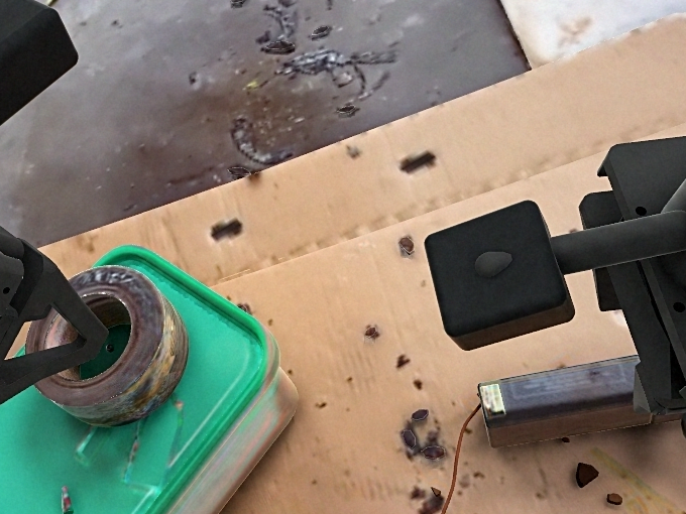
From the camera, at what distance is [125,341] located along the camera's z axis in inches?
17.76

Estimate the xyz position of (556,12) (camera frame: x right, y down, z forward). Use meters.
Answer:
(0.153, -0.177, 0.603)

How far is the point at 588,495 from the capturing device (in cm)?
42.7

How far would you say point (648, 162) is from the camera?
318mm

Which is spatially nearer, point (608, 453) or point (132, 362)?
point (132, 362)

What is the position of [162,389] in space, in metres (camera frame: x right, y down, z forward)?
(-0.098, 0.072, 0.417)

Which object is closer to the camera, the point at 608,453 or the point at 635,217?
the point at 635,217

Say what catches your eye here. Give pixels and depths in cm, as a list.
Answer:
- green lid (18, 442): 43.1 cm
- black battery pack (580, 398): 42.0 cm
- thick grayish-brown ring (130, 399): 40.3 cm

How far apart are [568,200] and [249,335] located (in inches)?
8.86

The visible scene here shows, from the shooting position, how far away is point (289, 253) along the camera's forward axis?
0.544 m

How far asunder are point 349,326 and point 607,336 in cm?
15.1

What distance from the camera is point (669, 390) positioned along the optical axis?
0.957ft

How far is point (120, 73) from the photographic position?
0.682m

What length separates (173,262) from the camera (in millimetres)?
558

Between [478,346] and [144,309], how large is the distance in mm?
199

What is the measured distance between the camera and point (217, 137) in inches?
24.35

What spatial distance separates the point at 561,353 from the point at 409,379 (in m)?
0.088
